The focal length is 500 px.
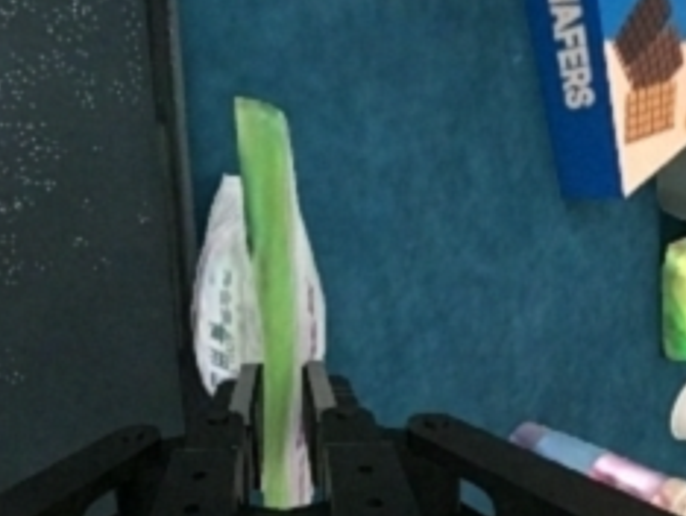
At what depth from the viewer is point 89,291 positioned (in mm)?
208

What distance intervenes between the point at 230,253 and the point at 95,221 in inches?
2.99

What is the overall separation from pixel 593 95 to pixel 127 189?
29.4 centimetres

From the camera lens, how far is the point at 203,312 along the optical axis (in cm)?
19.0

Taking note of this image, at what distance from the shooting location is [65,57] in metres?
0.198

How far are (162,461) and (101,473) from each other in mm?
16

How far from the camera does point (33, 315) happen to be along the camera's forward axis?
19.5 centimetres

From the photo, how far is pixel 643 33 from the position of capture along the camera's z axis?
0.363 m

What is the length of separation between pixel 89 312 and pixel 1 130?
0.081 m

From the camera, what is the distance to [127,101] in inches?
8.41

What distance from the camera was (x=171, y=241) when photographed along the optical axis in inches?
8.98

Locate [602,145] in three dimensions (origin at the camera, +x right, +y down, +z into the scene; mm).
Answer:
(160, -68, 370)

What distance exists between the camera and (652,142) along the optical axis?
15.24 inches

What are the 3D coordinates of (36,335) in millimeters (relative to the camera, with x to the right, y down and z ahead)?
(-137, 35, 196)

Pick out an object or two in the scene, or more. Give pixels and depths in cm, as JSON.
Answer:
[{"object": "lidded food box", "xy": [681, 180], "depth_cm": 46.3}]
